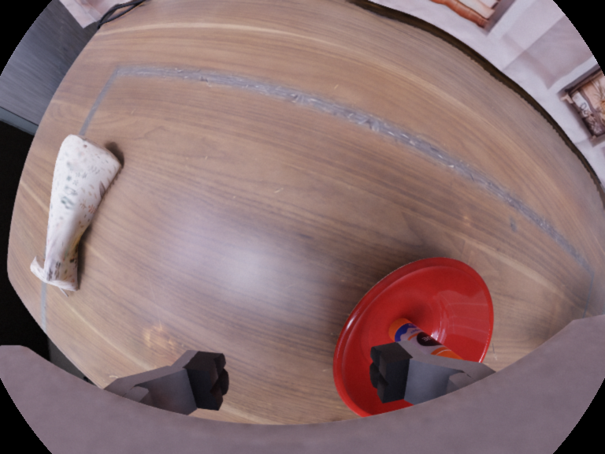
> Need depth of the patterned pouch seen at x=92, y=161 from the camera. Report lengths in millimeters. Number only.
175
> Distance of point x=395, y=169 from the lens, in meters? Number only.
0.218
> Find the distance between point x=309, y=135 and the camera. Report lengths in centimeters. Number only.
21.8
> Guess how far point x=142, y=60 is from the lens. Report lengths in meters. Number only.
0.222
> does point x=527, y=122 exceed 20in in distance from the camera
Nope
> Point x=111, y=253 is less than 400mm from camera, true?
Yep
